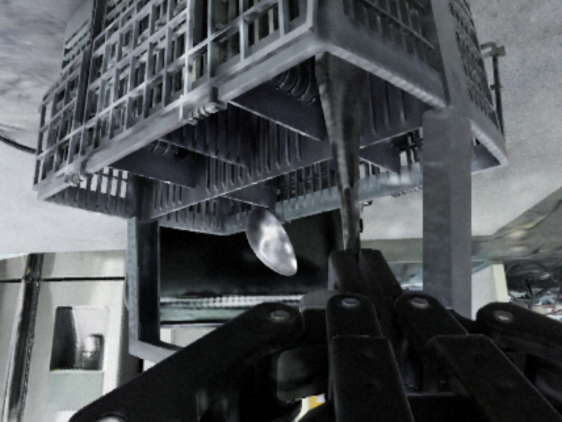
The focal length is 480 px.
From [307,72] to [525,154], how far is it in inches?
17.21

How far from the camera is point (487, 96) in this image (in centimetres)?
24.5

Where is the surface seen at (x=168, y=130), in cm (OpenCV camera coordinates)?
(-4.5, -3.2, 19.1)

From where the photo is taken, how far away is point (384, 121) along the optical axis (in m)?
0.207

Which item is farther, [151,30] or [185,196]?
[185,196]

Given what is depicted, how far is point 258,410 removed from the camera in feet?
0.387

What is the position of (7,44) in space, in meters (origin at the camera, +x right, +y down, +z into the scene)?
(-0.192, -0.117, 0.328)

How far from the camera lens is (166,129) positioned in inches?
7.46

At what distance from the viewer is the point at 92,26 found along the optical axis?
0.269 meters

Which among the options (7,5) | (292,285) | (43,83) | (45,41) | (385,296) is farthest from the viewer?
(292,285)

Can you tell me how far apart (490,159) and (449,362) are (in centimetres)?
17.7

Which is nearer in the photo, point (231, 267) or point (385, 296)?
point (385, 296)

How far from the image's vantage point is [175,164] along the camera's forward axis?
0.286m

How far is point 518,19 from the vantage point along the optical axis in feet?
1.055

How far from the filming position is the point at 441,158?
0.580ft

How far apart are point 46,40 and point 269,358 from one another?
305 millimetres

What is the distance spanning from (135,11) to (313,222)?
28.6 centimetres
